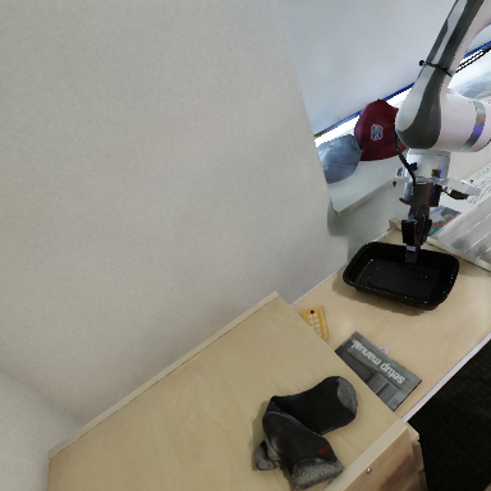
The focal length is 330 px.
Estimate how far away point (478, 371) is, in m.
1.200
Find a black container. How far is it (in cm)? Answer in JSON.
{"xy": [368, 269], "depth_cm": 78.9}
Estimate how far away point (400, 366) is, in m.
0.584
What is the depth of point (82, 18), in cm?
47.9
